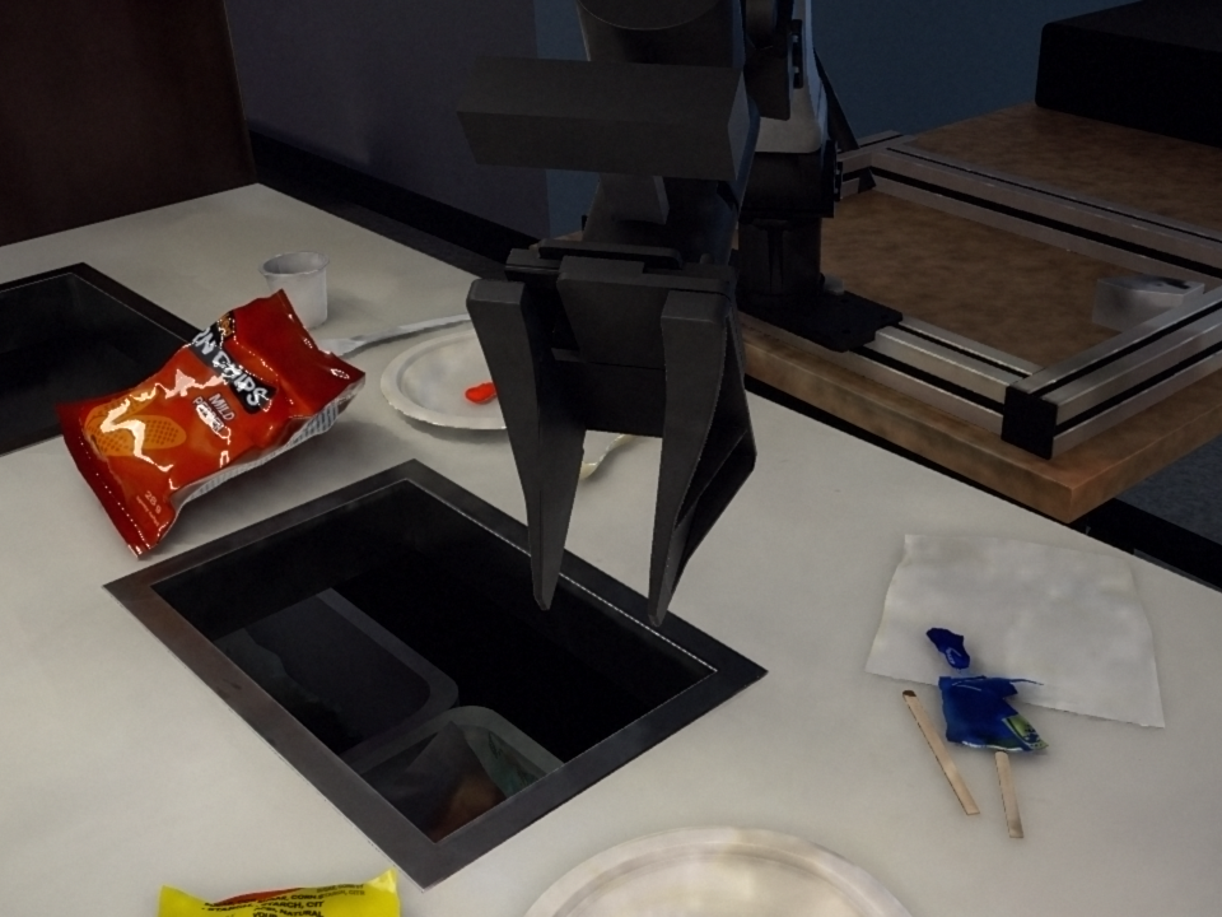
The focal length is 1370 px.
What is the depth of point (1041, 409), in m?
0.88
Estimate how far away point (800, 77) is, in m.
0.58
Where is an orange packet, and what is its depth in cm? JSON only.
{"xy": [280, 400], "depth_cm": 75.2}
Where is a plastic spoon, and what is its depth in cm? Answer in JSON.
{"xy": [360, 340], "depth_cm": 94.8}
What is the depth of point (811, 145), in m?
0.92
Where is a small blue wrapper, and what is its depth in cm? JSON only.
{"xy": [982, 694], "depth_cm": 59.4}
